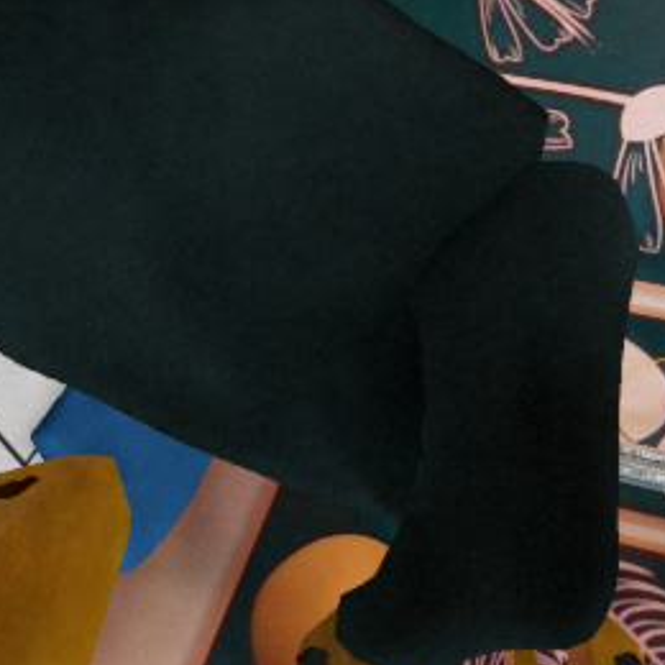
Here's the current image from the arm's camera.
Prompt: Compute the depth of pixel (147, 592) in camera coordinates. (in centimetres)
Response: 77.0 cm.

Prompt: how far pixel (369, 141) from pixel (369, 292)
(in centimetres)
Response: 2.4 cm.

Prompt: Is the distance from the camera to pixel (407, 98) smaller than the distance from the camera to pixel (525, 617)? (Y/N)
Response: N.

